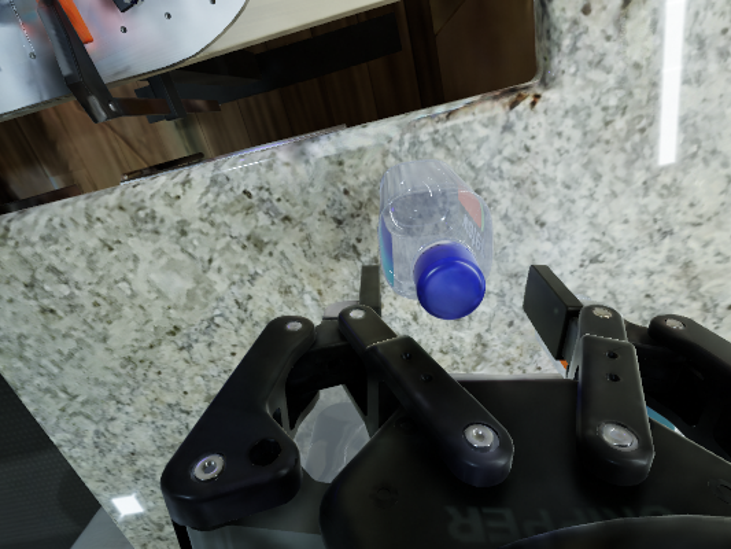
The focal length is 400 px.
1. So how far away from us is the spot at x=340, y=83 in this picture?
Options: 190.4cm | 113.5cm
113.5cm
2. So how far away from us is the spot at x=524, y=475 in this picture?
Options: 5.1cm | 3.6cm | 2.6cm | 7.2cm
7.2cm
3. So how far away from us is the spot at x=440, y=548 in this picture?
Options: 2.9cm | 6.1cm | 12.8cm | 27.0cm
6.1cm
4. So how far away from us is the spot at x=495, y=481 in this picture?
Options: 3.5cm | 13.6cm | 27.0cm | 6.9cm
6.9cm
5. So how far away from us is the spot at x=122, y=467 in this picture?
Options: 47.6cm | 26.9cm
47.6cm
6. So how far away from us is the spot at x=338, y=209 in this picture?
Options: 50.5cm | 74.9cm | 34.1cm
34.1cm
